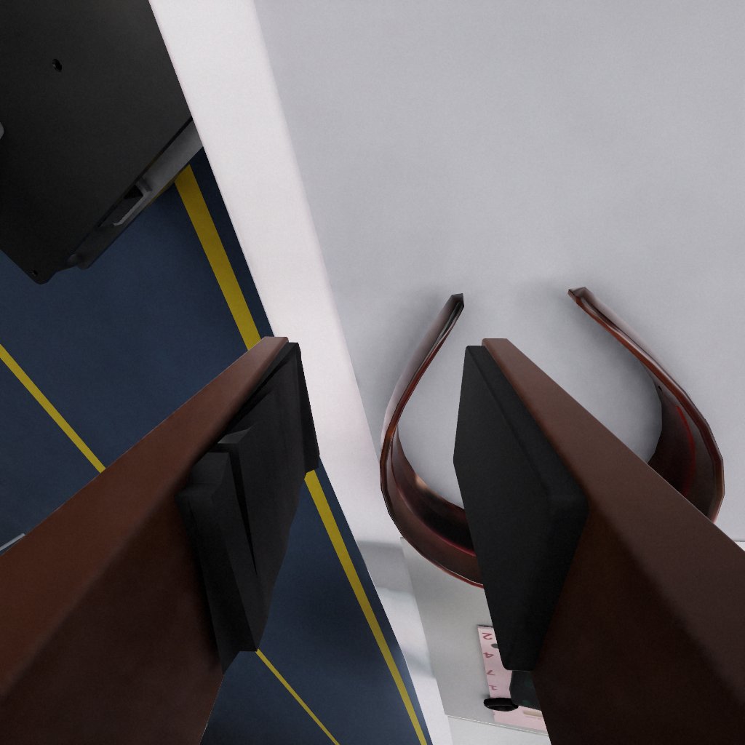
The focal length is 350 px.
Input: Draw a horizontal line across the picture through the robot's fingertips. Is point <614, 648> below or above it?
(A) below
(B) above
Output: (A) below
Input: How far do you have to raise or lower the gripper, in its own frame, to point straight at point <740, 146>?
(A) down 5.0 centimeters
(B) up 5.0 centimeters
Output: (B) up 5.0 centimeters
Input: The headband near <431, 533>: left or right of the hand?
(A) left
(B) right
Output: (B) right
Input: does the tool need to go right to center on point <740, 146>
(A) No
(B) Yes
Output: (B) Yes
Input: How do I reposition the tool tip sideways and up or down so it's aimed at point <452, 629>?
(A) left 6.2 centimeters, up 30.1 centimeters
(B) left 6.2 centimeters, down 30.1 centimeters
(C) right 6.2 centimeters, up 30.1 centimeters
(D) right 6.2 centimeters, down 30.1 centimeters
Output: (D) right 6.2 centimeters, down 30.1 centimeters
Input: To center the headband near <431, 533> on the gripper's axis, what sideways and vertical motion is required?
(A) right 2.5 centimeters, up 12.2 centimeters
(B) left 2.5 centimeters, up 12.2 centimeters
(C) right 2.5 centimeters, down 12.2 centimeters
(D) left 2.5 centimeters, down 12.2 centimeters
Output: (C) right 2.5 centimeters, down 12.2 centimeters
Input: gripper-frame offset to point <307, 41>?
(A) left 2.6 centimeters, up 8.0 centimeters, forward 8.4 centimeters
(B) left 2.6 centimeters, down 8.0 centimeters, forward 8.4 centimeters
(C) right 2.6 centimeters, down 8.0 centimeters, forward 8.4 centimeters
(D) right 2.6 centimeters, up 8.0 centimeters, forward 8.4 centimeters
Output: (A) left 2.6 centimeters, up 8.0 centimeters, forward 8.4 centimeters
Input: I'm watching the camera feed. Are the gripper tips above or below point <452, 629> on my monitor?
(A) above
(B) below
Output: (A) above
